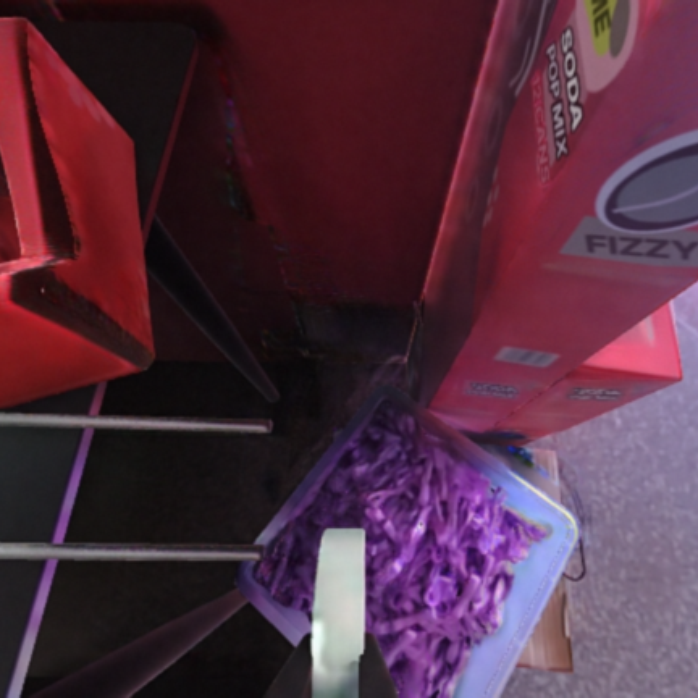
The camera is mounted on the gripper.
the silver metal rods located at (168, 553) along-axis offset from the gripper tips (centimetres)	4.8
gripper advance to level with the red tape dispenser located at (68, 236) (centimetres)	6.5
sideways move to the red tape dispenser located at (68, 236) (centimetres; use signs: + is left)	10.0
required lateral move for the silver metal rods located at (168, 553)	left
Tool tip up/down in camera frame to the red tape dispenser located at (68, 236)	up
